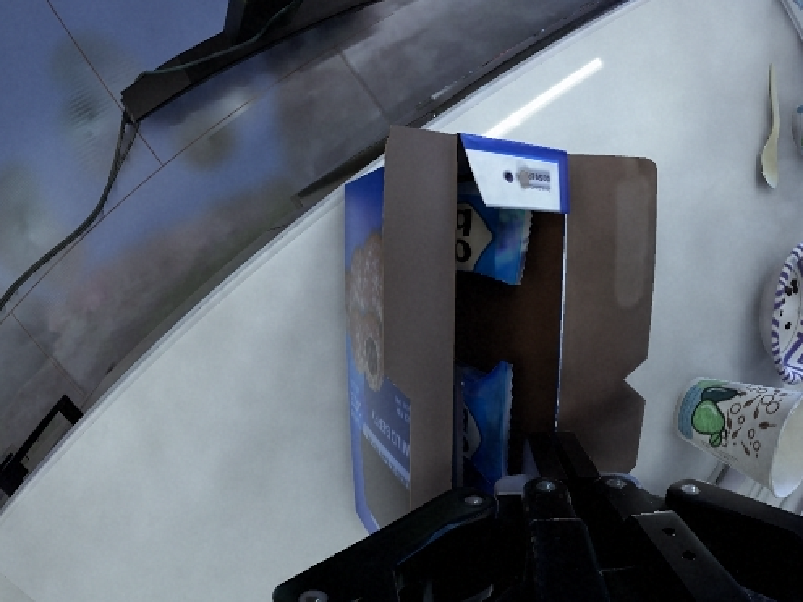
In which lateral direction, left or right, does the paper cup seen at x=716, y=416 sit relative to the gripper? -> From what I can see, right.
How far am I from pixel x=543, y=182, measured at the fingertips, in millimeters? -> About 91 mm straight-line.
What is the fingertip distance to pixel x=713, y=186, in millimeters? -> It's 352 mm.
Would the paper cup seen at x=716, y=416 remain out ahead of the end effector after it moves 140 mm forward? Write 1 for yes and 0 for no. -> 1
